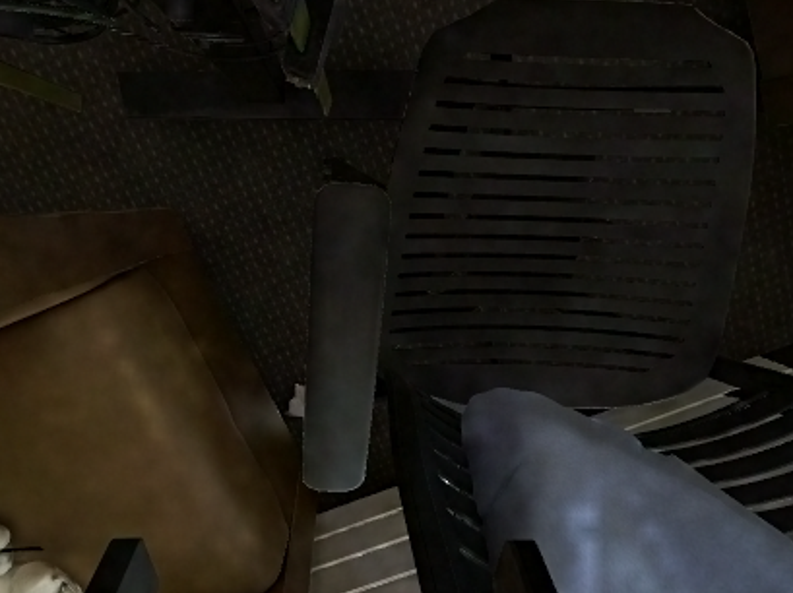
Laterally, pixel <392, 409> lies away from the gripper tips by 5 cm to the right.
The off-center distance of pixel <495, 495> from the gripper centerline is 11 cm to the right.
Measured along the approach axis, the fingertips are short of pixel <392, 409> by 17 cm.
The gripper's remaining advance to be level with pixel <495, 495> is 11 cm.
